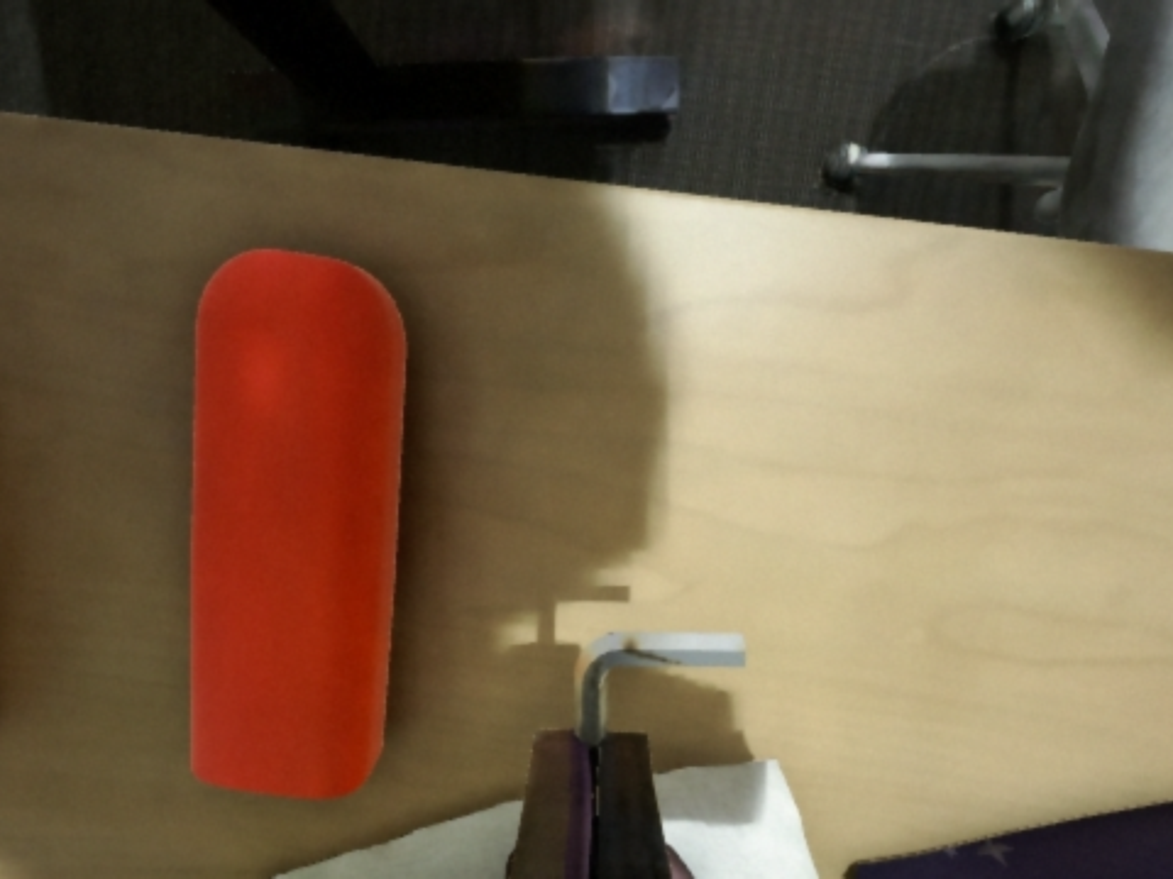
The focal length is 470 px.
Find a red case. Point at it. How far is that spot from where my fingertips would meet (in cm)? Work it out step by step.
Where the fingertips would meet: pixel (590, 796), depth ~ 6.7 cm
Red case: pixel (265, 604), depth ~ 9.5 cm
Forward = object depth - fingertip depth = 9.5 - 6.7 = 2.8 cm
Right of the fingertips ~ -6.6 cm
Down from the fingertips ~ -1.8 cm
Total distance = sqrt(forward**2 + right**2 + down**2) = sqrt(2.8**2 + (-6.6)**2 + (-1.8)**2) = 7.4 cm
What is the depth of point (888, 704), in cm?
11.9
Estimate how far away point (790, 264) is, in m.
0.103
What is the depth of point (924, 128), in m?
0.793
